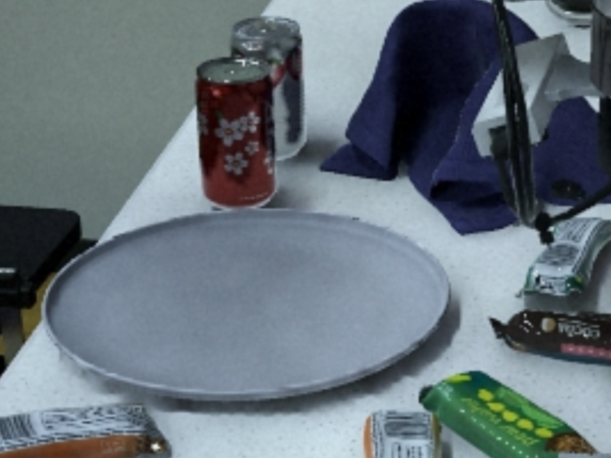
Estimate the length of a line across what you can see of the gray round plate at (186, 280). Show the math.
Physical span ≈ 26.7 cm
Edges: (41, 304), (447, 304)
Apparent span = 447 - 41 = 406 px
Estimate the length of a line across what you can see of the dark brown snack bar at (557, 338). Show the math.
Physical span ≈ 3.0 cm
Edges: (556, 359), (560, 311)
Apparent span = √((560 - 556)² + (359 - 311)²) = 48 px
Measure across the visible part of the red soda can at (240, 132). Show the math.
Physical span ≈ 5.5 cm
Edges: (199, 135), (274, 130)
Apparent span = √((274 - 199)² + (135 - 130)²) = 75 px
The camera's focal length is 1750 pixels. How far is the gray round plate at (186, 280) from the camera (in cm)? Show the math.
Distance = focal length · physical span / apparent span = 1750 · 26.7 / 406 = 115.1 cm
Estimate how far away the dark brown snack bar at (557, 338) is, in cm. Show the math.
Distance = focal length · physical span / apparent span = 1750 · 3.0 / 48 = 109.4 cm
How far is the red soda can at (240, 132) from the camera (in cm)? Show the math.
Distance = focal length · physical span / apparent span = 1750 · 5.5 / 75 = 128.3 cm
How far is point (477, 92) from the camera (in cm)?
133.3
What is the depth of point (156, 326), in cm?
113.4
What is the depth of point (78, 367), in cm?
109.3
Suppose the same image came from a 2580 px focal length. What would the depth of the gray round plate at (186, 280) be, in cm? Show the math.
Distance = focal length · physical span / apparent span = 2580 · 26.7 / 406 = 169.7 cm
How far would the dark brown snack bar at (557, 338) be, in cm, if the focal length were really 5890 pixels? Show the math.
Distance = focal length · physical span / apparent span = 5890 · 3.0 / 48 = 368.1 cm
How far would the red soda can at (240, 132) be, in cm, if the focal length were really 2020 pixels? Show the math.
Distance = focal length · physical span / apparent span = 2020 · 5.5 / 75 = 148.1 cm
